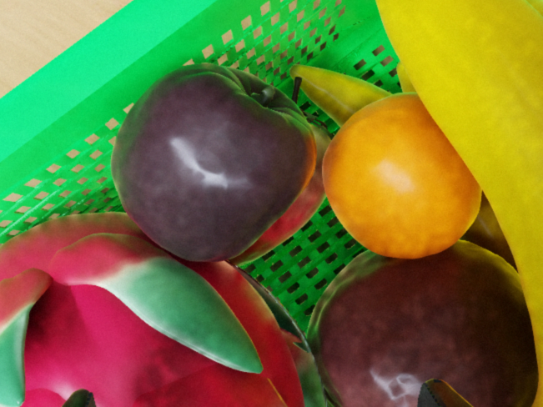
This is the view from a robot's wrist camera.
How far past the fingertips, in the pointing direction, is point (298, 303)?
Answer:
In the gripper's forward direction, the gap from the tips to point (298, 303) measures 0.101 m.
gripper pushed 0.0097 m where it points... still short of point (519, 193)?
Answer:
yes
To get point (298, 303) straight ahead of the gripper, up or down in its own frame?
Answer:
In the end effector's frame, pointing straight at point (298, 303) requires the gripper to move down.
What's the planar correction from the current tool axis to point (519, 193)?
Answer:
To point right at point (519, 193), I need to shift 0.062 m right and 0.038 m up.
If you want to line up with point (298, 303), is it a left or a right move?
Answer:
To line up with point (298, 303), the gripper must shift right.
